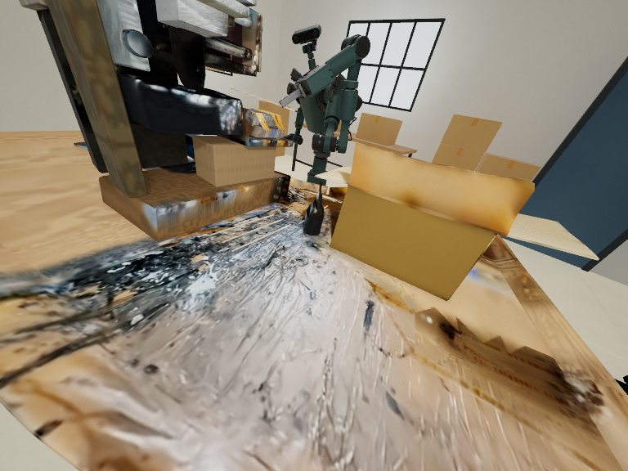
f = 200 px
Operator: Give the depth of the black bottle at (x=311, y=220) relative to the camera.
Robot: The depth is 53.4 centimetres.
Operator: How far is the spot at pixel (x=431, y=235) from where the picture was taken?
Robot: The depth is 40.7 centimetres.
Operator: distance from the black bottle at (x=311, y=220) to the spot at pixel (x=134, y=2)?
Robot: They're about 45.3 centimetres apart.
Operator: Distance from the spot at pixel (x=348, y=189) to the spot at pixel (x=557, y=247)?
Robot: About 36.1 centimetres.
